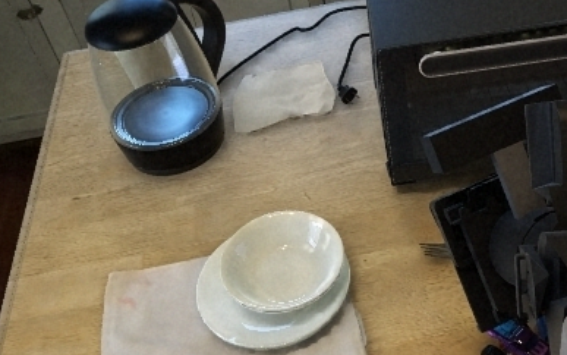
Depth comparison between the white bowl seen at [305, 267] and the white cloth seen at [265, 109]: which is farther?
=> The white cloth.
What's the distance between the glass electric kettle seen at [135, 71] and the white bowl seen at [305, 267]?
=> 31.0 cm.
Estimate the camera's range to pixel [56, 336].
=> 84.1 cm.
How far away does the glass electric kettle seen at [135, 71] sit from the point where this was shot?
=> 88.4 cm.
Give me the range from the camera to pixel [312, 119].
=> 102.9 cm.
